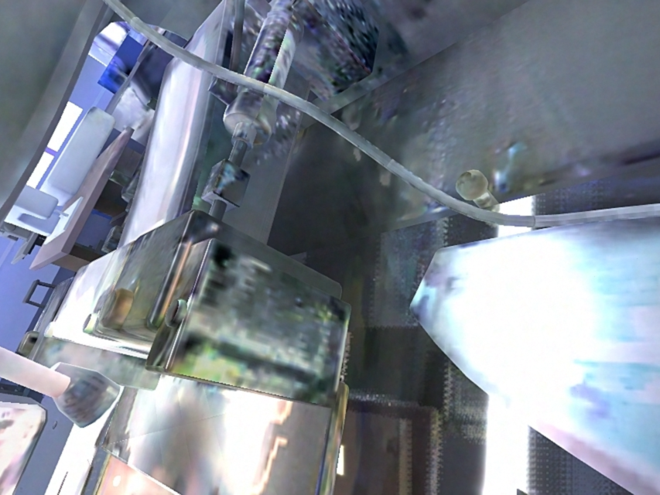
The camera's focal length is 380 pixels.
How much farther pixel 133,418 is than the white cable at 375,152 from the camera: 10.4cm.
The Euclidean distance from pixel 219,452 to the white cable at 375,152 measures 14.6cm.
Checking pixel 281,315 against pixel 428,380, the farther from the camera turns out to be pixel 428,380.
Taking depth into account, pixel 428,380 and pixel 364,269 are 7.3cm apart.
The distance from the camera to pixel 219,452 comes out to 16.9cm.
The camera sees pixel 364,269 at a depth of 21.0cm.
